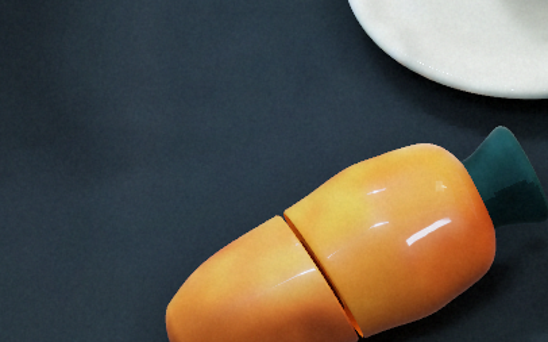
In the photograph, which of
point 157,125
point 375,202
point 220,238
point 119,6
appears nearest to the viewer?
point 375,202

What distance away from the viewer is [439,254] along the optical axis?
0.301 meters

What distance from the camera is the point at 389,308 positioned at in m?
0.304

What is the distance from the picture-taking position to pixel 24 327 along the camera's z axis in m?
0.343

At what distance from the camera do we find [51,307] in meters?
0.345

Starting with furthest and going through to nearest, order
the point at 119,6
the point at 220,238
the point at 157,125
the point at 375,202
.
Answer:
the point at 119,6, the point at 157,125, the point at 220,238, the point at 375,202

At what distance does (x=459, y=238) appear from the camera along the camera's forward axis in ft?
0.988

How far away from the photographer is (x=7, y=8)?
1.339 ft

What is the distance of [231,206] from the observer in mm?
353

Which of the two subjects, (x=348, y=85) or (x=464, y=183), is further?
(x=348, y=85)

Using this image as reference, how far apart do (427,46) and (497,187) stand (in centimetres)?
6.2

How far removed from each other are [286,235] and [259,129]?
6.4 centimetres

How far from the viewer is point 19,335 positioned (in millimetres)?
342

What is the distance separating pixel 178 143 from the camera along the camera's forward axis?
1.206ft

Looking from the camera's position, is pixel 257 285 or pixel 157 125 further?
pixel 157 125

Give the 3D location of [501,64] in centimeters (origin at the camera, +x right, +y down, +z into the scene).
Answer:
(5.3, -2.5, 35.3)

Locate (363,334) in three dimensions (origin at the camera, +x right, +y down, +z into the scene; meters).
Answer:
(0.018, 0.033, 0.310)

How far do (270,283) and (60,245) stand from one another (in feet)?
0.238

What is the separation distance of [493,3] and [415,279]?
3.85 inches

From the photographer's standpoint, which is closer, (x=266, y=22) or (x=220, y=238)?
(x=220, y=238)

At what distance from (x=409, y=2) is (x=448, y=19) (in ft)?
0.035

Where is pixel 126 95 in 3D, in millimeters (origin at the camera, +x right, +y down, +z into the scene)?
(-37, -19, 381)

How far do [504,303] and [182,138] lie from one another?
0.301ft
